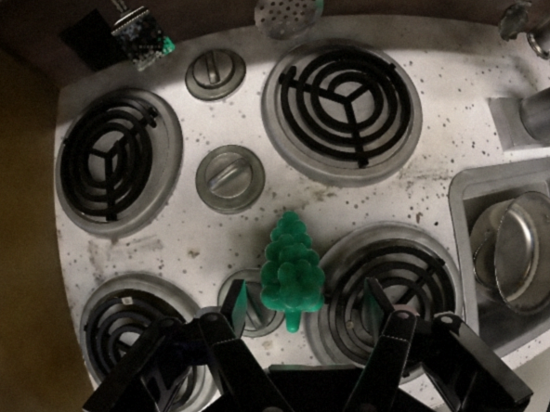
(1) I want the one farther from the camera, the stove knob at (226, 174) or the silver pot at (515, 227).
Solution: silver pot
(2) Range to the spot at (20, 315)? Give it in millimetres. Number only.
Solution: 151
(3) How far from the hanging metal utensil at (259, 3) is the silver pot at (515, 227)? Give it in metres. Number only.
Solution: 0.360
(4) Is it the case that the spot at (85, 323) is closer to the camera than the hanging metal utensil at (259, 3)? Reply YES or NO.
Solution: NO
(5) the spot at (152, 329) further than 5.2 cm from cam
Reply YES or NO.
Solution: YES
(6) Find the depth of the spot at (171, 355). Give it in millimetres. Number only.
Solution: 102
